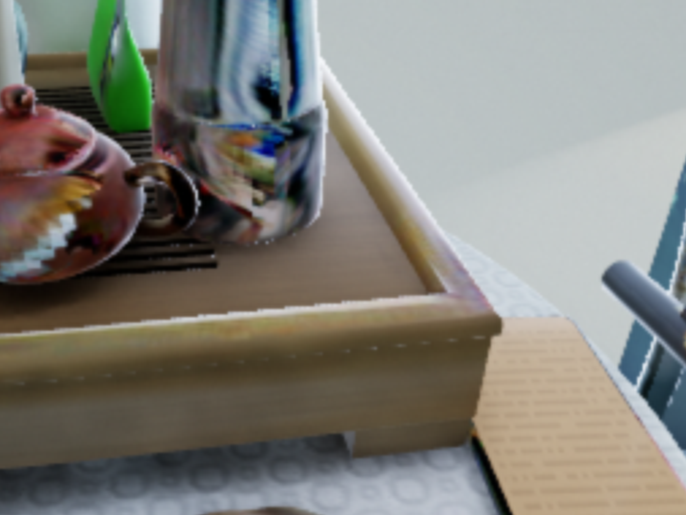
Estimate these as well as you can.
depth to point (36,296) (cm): 31.1
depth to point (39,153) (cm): 29.5
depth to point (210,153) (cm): 33.0
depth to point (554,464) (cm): 33.5
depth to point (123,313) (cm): 30.6
